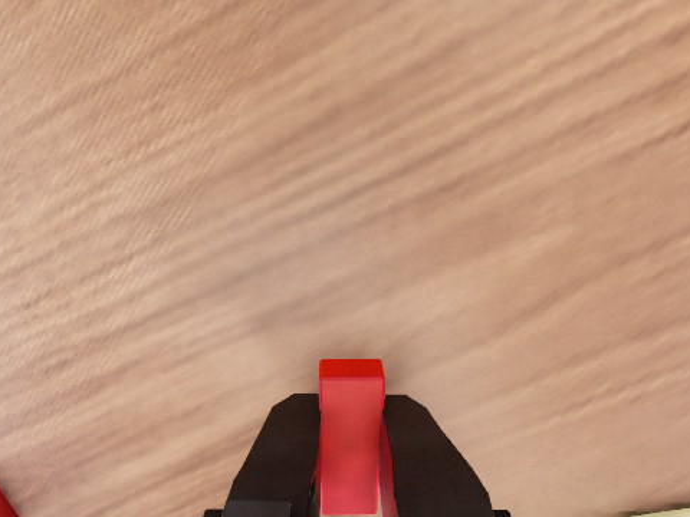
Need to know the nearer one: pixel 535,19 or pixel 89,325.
Pixel 535,19
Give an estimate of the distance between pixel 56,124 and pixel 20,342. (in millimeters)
69 mm
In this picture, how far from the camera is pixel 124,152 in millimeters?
106 mm
